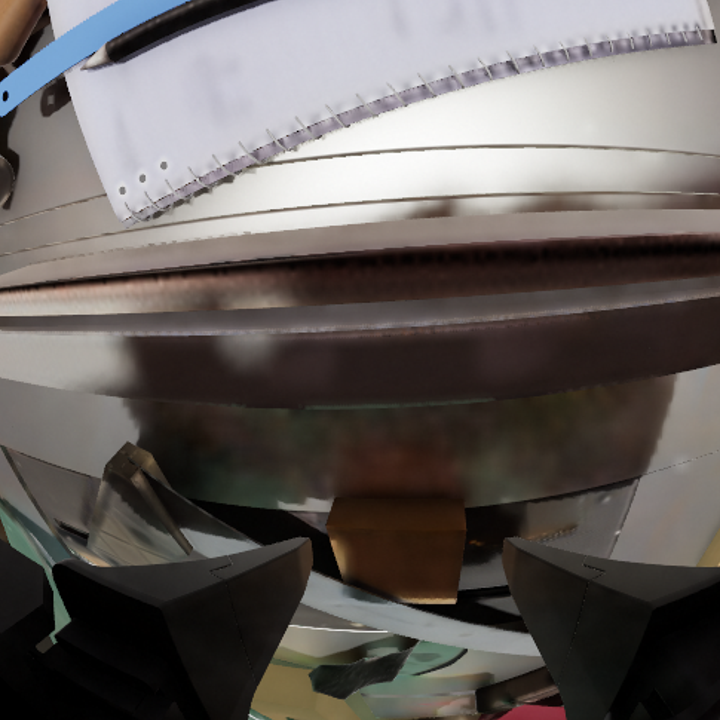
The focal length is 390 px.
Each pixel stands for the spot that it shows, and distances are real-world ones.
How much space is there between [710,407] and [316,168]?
6.99 inches

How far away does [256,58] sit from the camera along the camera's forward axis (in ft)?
0.245

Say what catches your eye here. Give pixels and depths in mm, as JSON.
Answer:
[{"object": "small wood block", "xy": [408, 567], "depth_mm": 141}, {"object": "metal rip fence", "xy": [615, 294], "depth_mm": 61}]

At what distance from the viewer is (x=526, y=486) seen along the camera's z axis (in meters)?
0.139

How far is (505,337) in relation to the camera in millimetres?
60

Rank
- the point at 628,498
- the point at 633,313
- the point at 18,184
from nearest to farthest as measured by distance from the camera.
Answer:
the point at 633,313 → the point at 18,184 → the point at 628,498

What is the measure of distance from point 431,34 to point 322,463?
14.0 centimetres

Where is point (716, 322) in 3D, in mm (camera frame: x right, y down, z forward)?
(69, -3, 55)

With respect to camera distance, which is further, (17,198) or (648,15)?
(17,198)

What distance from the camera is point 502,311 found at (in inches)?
2.43

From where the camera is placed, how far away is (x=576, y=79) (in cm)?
7.6

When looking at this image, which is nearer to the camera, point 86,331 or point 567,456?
point 86,331

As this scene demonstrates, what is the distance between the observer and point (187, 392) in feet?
0.237

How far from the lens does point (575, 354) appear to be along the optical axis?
6.0 centimetres

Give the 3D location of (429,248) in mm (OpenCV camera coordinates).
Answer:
(11, -18, 61)

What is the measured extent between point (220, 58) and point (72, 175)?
7.7cm

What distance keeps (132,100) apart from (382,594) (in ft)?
0.651

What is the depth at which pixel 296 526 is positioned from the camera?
0.531 feet
